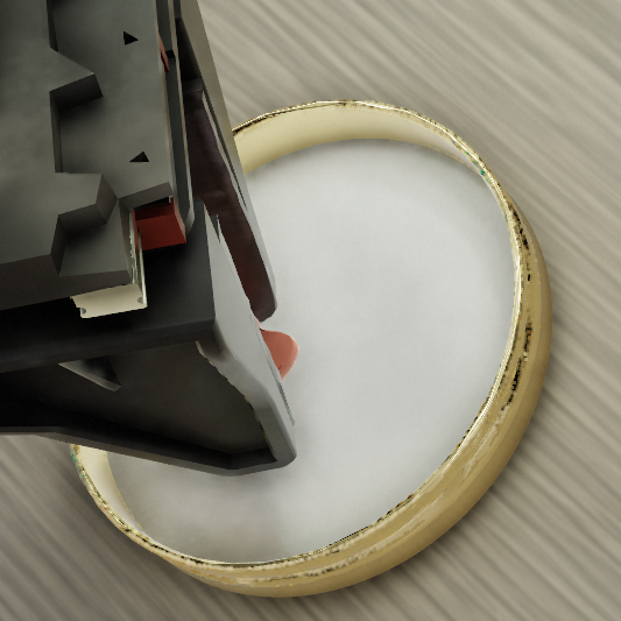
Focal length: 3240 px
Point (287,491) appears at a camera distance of 21 in.
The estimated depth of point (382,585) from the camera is 20 in.
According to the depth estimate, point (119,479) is 22 in from the camera.
